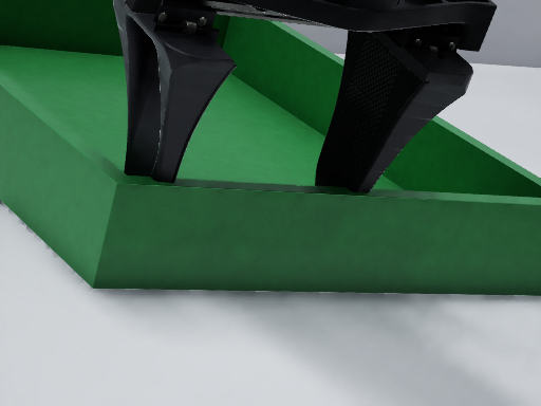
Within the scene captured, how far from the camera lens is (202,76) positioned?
0.631 metres

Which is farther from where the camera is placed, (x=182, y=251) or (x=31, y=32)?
(x=31, y=32)

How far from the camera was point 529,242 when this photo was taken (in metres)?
0.758

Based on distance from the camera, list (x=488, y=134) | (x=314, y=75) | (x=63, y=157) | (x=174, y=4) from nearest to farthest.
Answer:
(x=174, y=4) → (x=63, y=157) → (x=314, y=75) → (x=488, y=134)

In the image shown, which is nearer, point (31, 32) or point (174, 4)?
point (174, 4)

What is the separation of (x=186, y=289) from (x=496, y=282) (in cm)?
14.1

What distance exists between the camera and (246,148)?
2.806 feet

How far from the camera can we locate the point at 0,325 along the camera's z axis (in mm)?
612

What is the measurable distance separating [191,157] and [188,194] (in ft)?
0.520

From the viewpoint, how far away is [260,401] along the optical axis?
60.5 centimetres

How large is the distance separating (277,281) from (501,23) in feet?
1.703

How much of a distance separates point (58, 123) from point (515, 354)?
0.610ft

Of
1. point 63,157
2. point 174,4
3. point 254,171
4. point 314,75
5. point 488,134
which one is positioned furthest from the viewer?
point 488,134

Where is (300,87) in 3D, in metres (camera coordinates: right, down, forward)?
(0.014, -0.056, 0.925)

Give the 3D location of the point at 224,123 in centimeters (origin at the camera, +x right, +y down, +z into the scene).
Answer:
(-2.1, -3.7, 88.6)

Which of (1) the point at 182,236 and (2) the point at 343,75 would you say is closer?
(1) the point at 182,236

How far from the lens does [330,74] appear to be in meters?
0.905

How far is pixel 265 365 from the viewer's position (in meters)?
0.634

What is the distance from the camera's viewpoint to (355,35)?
0.709 meters

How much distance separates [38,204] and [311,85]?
252mm

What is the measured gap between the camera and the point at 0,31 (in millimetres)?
917

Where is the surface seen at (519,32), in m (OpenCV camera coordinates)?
(0.154, -0.106, 1.193)

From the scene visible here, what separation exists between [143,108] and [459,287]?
0.155 m
